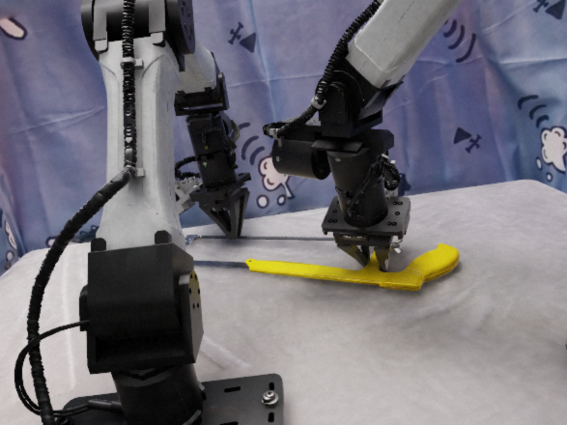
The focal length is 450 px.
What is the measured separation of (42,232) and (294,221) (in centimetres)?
49.3

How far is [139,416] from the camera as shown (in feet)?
1.123

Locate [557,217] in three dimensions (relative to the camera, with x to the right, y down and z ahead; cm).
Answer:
(43.5, 0.9, 70.3)

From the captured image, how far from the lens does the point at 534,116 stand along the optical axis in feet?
2.788

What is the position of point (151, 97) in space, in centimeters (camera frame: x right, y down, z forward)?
(-11.5, -10.0, 38.7)

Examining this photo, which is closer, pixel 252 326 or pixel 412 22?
pixel 412 22

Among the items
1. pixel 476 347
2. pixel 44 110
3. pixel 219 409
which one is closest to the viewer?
pixel 219 409

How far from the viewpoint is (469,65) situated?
88.1cm

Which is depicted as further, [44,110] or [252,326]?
[44,110]

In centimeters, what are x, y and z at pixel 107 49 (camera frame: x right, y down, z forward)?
(-15.7, -14.6, 40.1)

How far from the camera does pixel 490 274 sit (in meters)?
0.571

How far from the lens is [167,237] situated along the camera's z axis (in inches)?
13.56

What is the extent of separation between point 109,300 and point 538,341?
405mm

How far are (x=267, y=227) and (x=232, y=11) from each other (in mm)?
392

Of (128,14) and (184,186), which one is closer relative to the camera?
(128,14)

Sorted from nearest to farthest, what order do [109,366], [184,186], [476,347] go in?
[109,366], [476,347], [184,186]

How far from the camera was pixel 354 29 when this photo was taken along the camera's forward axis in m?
0.433

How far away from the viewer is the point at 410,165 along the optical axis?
2.838 feet

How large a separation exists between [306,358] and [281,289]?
0.494 feet

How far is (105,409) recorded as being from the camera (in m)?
0.379

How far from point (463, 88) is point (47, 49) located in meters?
0.781

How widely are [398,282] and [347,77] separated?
10.33 inches

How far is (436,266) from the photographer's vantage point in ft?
1.879
